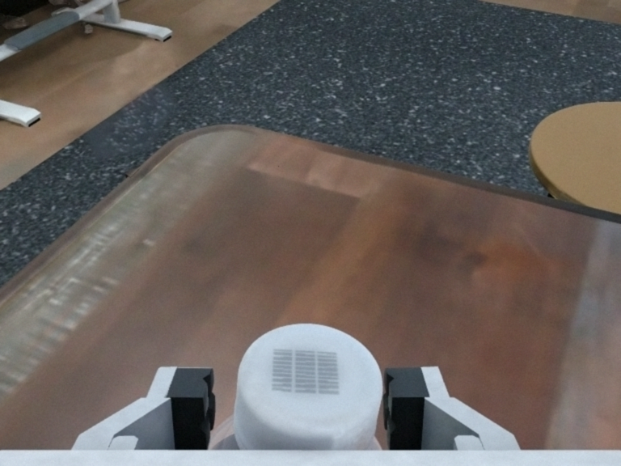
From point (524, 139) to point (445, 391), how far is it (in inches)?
68.26

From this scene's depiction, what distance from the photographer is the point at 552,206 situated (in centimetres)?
44.5

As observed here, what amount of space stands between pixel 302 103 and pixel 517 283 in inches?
63.56

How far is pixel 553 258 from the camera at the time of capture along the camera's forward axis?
40.5 cm

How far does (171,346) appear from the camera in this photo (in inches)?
13.92

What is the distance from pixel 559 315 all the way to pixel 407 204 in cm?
12.8

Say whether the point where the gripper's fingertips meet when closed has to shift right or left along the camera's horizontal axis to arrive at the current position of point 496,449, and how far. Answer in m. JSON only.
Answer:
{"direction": "right", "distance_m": 0.044}

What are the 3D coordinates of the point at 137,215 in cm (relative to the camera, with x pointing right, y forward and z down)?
(-11.8, 44.1, -1.2)

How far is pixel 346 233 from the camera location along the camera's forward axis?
0.42 metres

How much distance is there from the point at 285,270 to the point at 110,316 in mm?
106

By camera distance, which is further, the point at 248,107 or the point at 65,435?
the point at 248,107

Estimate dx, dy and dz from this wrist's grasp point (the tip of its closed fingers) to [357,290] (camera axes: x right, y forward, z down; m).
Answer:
(0.031, 0.202, -0.009)

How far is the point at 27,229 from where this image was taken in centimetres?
150.4

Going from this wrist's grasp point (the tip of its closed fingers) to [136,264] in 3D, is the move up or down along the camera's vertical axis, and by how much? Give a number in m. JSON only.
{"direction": "up", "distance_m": 0.024}

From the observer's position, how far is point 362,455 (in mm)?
129

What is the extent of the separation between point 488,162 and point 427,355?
1433mm

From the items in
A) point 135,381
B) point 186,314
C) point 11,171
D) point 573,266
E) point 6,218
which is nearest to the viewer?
point 135,381

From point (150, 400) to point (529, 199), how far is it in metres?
0.35

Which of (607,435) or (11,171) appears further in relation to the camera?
(11,171)

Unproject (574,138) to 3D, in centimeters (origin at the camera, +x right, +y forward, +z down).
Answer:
(38.9, 95.7, -13.9)

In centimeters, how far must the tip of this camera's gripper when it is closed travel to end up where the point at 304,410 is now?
4.9

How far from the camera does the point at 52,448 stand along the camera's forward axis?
1.007 ft

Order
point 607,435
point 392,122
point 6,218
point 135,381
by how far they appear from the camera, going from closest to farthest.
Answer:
1. point 607,435
2. point 135,381
3. point 6,218
4. point 392,122

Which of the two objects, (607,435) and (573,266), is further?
(573,266)

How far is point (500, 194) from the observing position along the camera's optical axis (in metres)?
0.46

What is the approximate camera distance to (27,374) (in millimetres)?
340

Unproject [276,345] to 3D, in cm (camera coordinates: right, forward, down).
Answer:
(-0.8, 14.9, 2.6)
